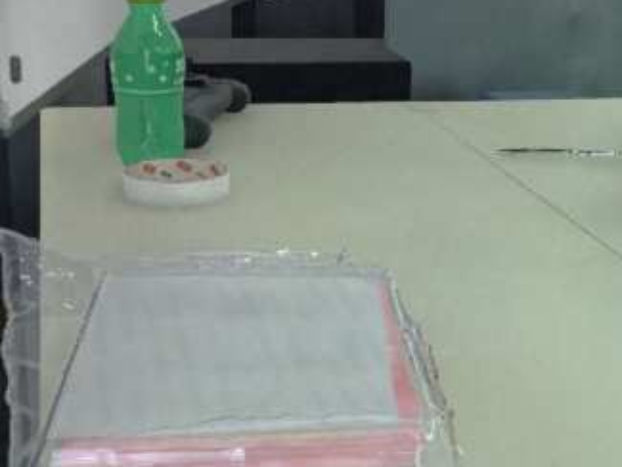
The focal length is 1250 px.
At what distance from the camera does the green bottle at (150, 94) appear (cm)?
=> about 107.0 cm
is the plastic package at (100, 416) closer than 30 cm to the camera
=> no
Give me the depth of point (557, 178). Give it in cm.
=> about 109.4 cm
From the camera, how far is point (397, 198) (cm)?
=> about 102.5 cm
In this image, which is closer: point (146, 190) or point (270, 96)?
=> point (146, 190)
